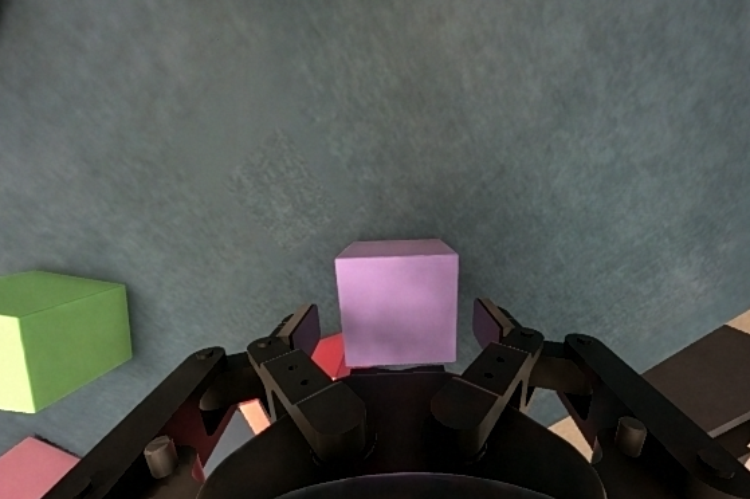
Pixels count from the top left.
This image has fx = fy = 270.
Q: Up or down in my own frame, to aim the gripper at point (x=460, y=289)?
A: down
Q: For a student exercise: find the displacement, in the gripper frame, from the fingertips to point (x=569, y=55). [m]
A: right 0.118; up 0.154; forward 0.073
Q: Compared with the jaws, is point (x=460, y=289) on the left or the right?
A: right
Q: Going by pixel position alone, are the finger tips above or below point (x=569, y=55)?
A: below
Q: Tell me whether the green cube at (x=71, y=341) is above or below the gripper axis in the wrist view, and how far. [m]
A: down 0.034
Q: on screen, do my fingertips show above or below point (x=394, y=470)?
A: above
